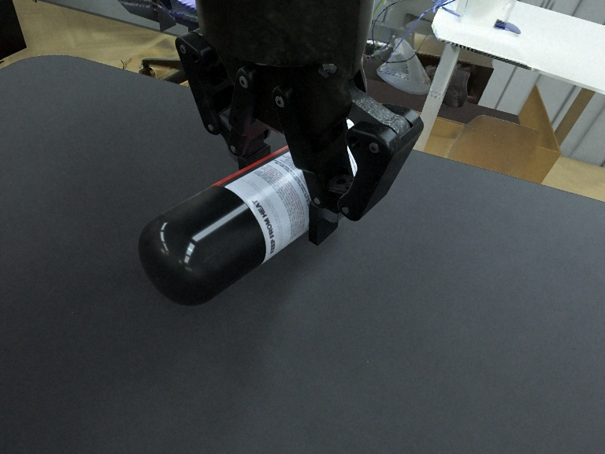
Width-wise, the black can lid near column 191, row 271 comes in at 6.1 centimetres.
